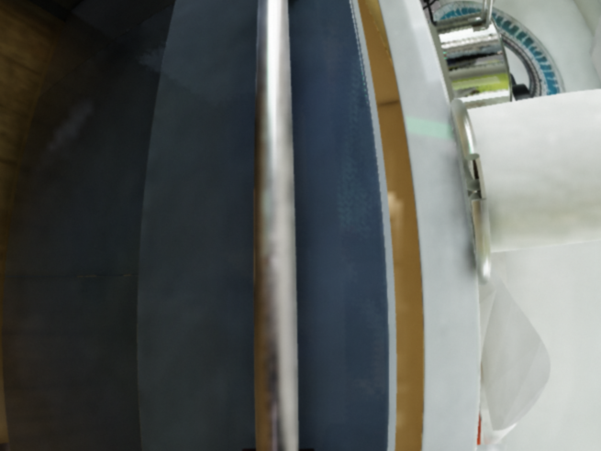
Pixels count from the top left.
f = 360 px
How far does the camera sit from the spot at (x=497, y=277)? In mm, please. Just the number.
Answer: 419
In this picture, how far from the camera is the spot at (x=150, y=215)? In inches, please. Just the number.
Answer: 8.1
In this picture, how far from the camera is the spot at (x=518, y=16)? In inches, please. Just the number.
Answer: 32.5
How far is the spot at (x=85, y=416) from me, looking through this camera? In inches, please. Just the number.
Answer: 14.5
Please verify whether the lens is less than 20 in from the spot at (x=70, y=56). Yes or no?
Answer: no
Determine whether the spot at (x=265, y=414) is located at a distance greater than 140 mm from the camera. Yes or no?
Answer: no
